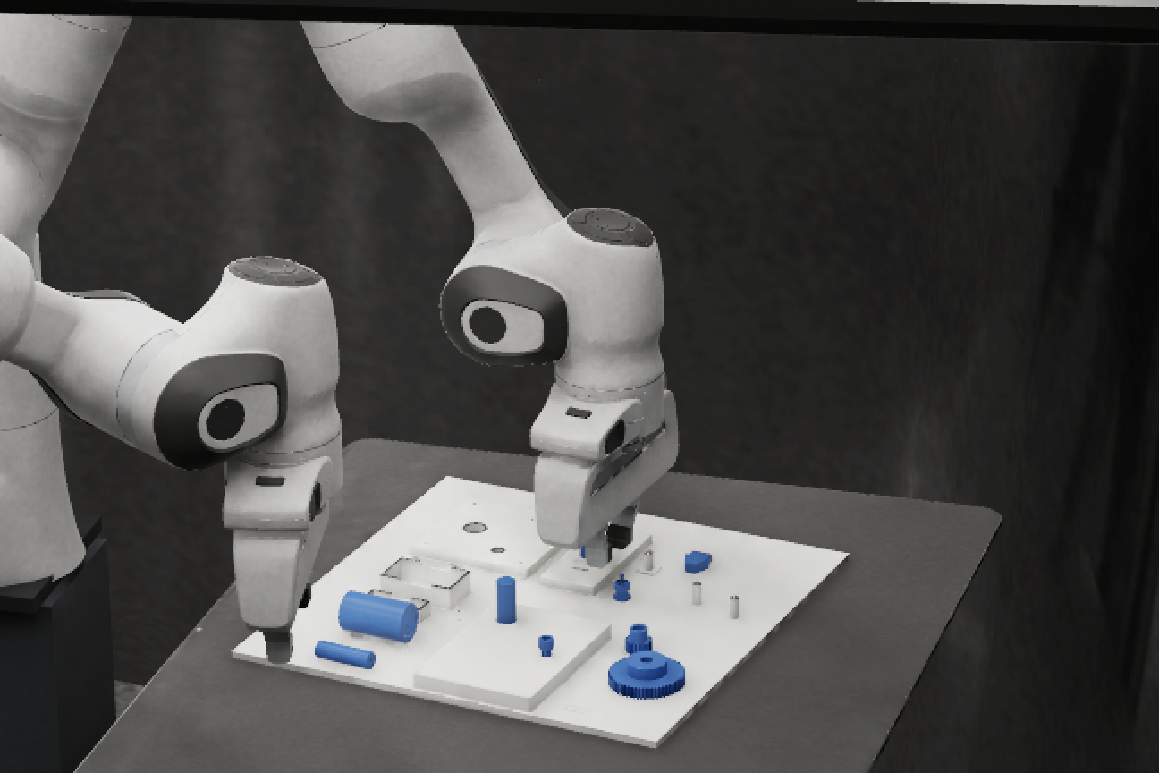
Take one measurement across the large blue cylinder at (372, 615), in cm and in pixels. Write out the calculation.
Real span: about 6.4 cm
Edge pixels: (339, 608), (416, 624)
Span in the image = sqrt((416 - 339)^2 + (624 - 608)^2) = 79 px
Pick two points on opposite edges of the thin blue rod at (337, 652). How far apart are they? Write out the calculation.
Real span: about 5.2 cm
Edge pixels: (314, 647), (375, 661)
Span in the image = sqrt((375 - 314)^2 + (661 - 647)^2) = 63 px
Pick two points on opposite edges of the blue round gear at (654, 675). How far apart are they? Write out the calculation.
Real span: about 6.2 cm
Edge pixels: (608, 675), (685, 675)
Span in the image = 685 - 608 = 77 px
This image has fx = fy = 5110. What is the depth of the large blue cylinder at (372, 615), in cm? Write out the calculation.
Depth = focal length * real span / span in the image = 5110 * 6.4 / 79 = 414.0 cm
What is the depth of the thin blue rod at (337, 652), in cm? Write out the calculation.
Depth = focal length * real span / span in the image = 5110 * 5.2 / 63 = 421.8 cm
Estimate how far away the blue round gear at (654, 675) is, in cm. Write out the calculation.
Depth = focal length * real span / span in the image = 5110 * 6.2 / 77 = 411.5 cm
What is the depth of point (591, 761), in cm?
400.0
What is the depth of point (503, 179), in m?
4.205
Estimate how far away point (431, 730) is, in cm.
405.4
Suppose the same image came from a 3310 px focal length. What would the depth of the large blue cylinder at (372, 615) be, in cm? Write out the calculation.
Depth = focal length * real span / span in the image = 3310 * 6.4 / 79 = 268.2 cm
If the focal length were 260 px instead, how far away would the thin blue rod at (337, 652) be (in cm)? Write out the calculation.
Depth = focal length * real span / span in the image = 260 * 5.2 / 63 = 21.5 cm
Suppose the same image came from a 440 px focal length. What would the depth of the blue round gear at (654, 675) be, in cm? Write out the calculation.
Depth = focal length * real span / span in the image = 440 * 6.2 / 77 = 35.4 cm
